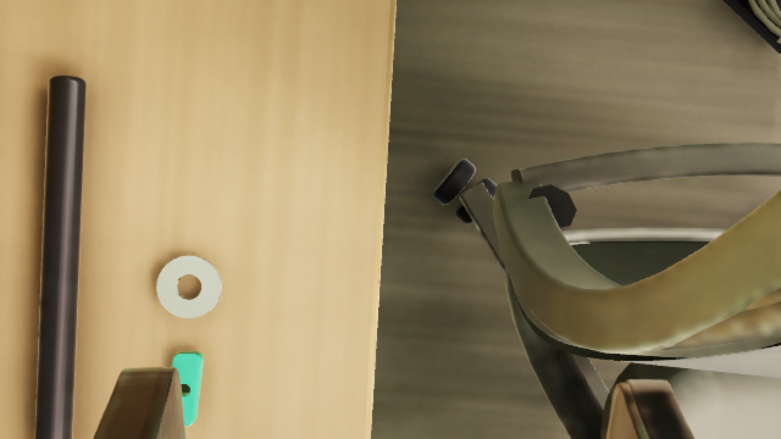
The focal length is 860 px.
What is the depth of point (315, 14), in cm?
27.2
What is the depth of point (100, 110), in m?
0.270
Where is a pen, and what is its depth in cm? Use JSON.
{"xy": [62, 356], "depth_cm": 26.1}
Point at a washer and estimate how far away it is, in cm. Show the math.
Location: (211, 279)
Opposite edges: (166, 309), (212, 263)
Apparent size = √((212 - 166)² + (309 - 263)²) = 65 px
True size ≈ 2.0 cm
Distance from the camera = focal length · true size / apparent size = 860 · 2.0 / 65 = 26.5 cm
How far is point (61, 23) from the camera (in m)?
0.270
